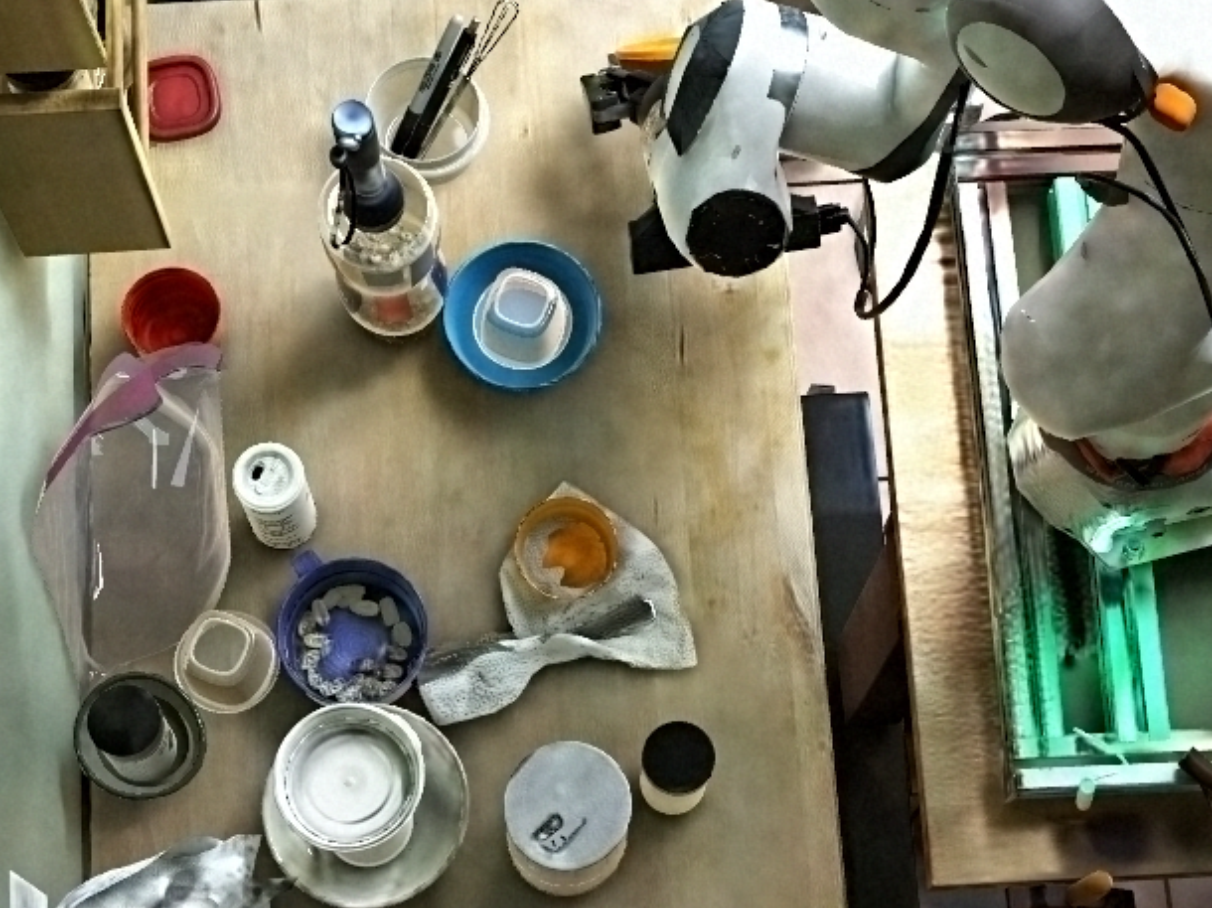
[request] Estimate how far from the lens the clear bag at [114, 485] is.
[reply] 1.79 meters
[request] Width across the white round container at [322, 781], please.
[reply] 0.10 meters
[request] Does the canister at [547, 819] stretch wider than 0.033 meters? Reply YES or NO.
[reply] YES
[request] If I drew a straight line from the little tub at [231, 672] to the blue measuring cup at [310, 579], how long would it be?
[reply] 0.09 meters
